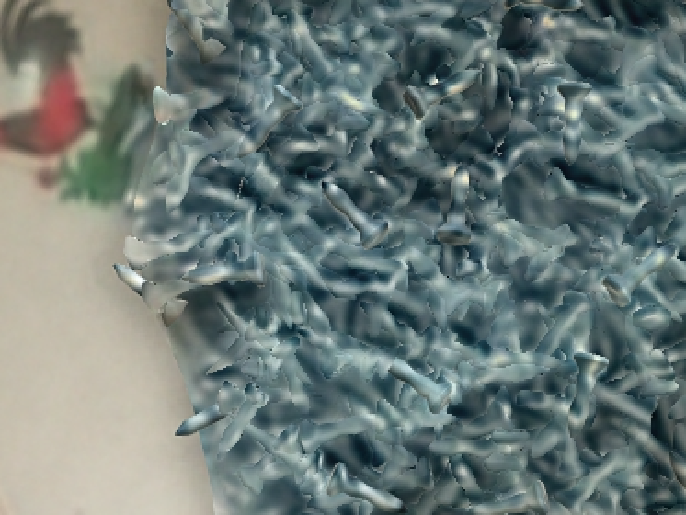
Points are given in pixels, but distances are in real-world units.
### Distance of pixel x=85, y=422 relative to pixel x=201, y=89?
56 mm.

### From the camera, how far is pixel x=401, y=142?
323 mm.

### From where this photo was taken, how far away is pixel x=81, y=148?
322 mm.

